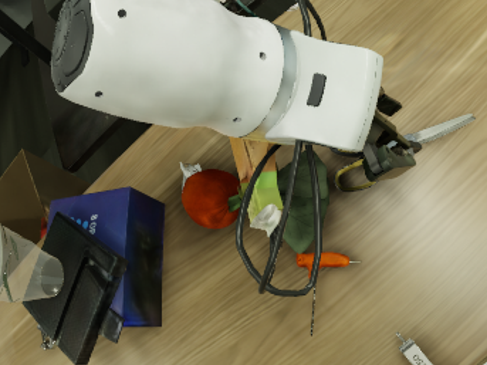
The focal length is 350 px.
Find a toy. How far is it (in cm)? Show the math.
Pixel: (210, 196)
Opposite edges: (210, 169), (210, 228)
Apparent size = 228 − 169 = 59 px
Actual size ≈ 7.1 cm
Depth = focal length × actual size ÷ apparent size = 350 × 7.1 ÷ 59 = 42.1 cm
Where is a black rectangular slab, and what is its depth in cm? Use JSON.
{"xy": [95, 294], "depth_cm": 35.6}
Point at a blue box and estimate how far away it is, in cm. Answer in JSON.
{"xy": [118, 212], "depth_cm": 41.6}
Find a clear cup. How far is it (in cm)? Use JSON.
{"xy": [30, 271], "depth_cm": 33.7}
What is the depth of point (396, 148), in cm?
33.8
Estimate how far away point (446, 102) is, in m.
0.412
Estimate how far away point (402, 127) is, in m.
0.421
